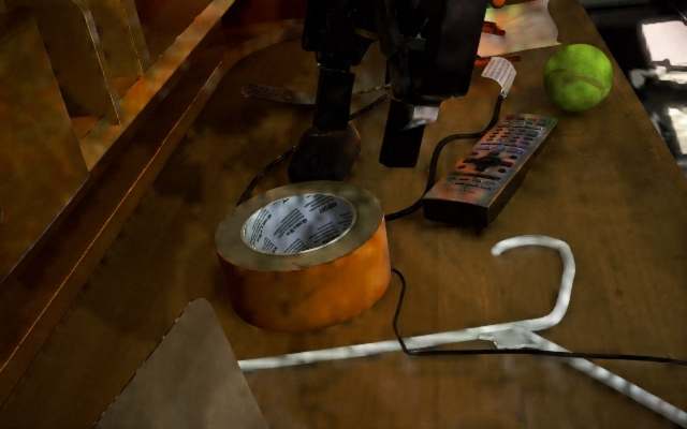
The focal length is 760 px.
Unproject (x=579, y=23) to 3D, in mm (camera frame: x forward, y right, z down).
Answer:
(938, 292, -237)

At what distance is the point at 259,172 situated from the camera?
27.78 inches

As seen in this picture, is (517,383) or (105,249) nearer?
(517,383)

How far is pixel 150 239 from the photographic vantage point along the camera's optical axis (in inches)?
24.62

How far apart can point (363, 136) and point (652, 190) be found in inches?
10.92

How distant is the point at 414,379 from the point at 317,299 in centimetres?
8.1

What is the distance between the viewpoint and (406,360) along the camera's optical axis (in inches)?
17.67

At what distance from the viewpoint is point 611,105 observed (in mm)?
713

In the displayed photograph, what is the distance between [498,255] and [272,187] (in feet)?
0.761

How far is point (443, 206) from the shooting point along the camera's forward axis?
55.0cm

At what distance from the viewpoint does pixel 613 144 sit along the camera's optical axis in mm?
645

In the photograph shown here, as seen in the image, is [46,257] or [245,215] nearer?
[245,215]

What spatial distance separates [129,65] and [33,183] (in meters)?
0.182

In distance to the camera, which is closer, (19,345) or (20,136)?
(20,136)

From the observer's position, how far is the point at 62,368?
0.494 metres

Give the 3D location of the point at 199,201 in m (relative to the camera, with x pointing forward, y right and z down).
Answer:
(0.673, -0.128, -0.012)

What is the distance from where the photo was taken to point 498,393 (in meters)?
0.415
